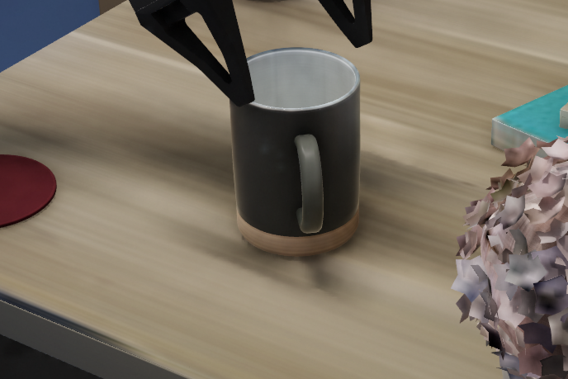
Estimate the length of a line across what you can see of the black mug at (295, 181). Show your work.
Real size: about 12.9 cm
Endpoints: (294, 47), (296, 256)
Apparent size = sqrt((296 - 294)^2 + (256 - 47)^2) = 209 px
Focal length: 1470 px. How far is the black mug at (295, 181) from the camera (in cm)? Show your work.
Depth = focal length * real size / apparent size = 1470 * 12.9 / 209 = 90.7 cm
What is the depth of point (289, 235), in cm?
88.6
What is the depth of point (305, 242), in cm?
88.8
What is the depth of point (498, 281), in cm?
65.2
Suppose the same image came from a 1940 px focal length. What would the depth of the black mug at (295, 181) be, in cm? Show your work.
Depth = focal length * real size / apparent size = 1940 * 12.9 / 209 = 119.7 cm
